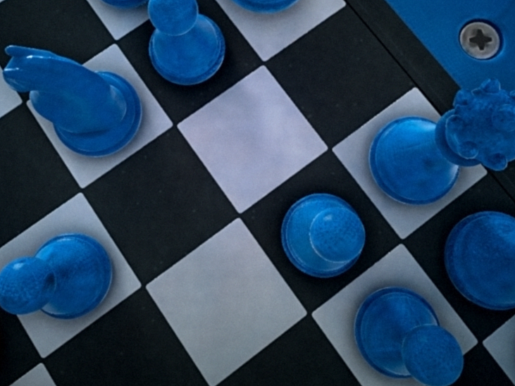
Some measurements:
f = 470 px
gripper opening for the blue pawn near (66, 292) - 1.4 centimeters.
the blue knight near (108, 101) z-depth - 7.9 centimeters.
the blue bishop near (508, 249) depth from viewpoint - 7.5 centimeters.
